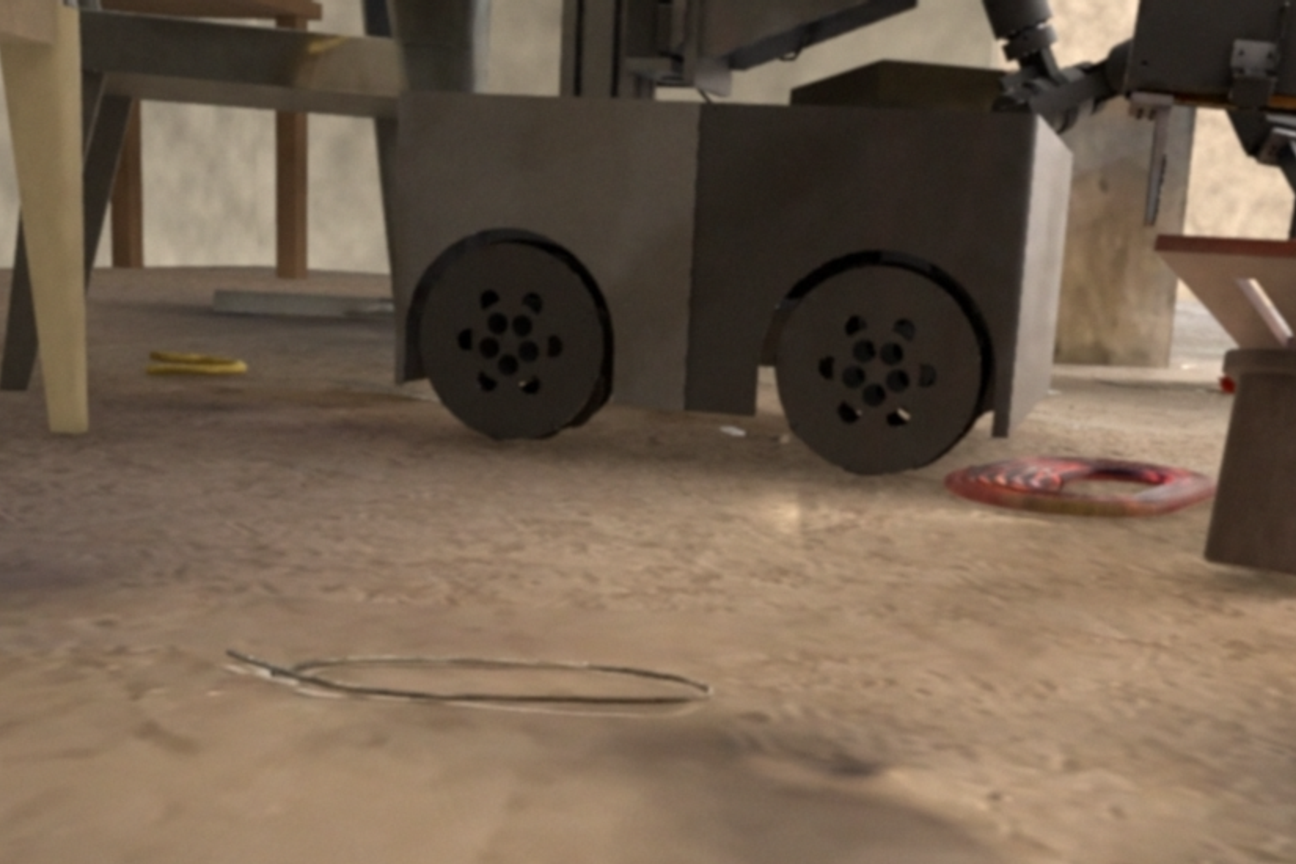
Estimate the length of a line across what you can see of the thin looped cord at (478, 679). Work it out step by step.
True size ~ 20.0 cm
Endpoints: (270, 672), (709, 687)
Size in the image = sqrt((709 - 270)**2 + (687 - 672)**2) = 439 px
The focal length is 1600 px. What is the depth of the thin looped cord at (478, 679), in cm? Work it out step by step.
Distance = focal length * true size / size in the image = 1600 * 20.0 / 439 = 72.9 cm
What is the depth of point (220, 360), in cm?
209.8
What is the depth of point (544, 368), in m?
1.45
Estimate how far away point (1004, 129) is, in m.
1.30
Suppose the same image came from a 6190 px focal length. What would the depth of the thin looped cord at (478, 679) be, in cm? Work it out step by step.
Distance = focal length * true size / size in the image = 6190 * 20.0 / 439 = 282.0 cm
